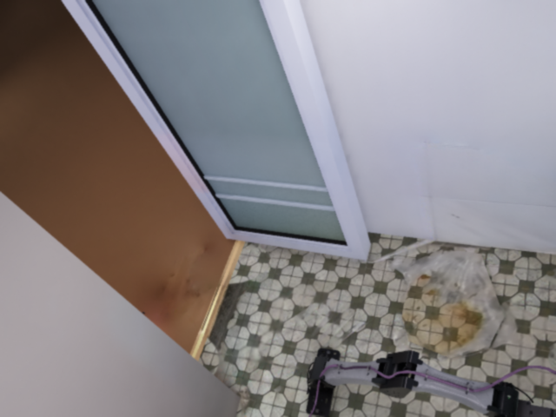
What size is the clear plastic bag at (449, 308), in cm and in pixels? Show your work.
Real span ≈ 34.6 cm
Endpoints: (434, 252), (463, 354)
Span in pixels = √((463 − 434)² + (354 − 252)²) = 106 px
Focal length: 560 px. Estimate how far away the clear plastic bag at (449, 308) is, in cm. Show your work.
Depth = focal length × real span ÷ span in pixels = 560 × 34.6 ÷ 106 = 182.8 cm
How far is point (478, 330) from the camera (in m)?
1.655
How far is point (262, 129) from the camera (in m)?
1.465
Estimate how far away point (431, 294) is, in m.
1.756
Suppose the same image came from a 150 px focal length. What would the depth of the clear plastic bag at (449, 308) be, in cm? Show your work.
Depth = focal length × real span ÷ span in pixels = 150 × 34.6 ÷ 106 = 49.0 cm
